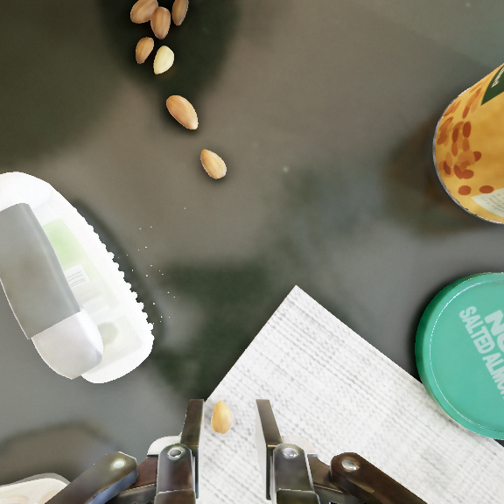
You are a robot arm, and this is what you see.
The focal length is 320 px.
Question: does the tool need to go right to center on pixel (x=172, y=287)
True or false?
Answer: false

Question: Give the straight-line distance between the almond at (x=144, y=8) and the tool tip. [cm]
Answer: roughly 22.6 cm

Question: Is the green round plastic lid beyond where the jaws end up after a 3.6 cm advance along their pointing direction? True or false?
Answer: false

Question: Distance, please: fingertips to the nut at (x=226, y=420). [cm]
Answer: roughly 1.2 cm

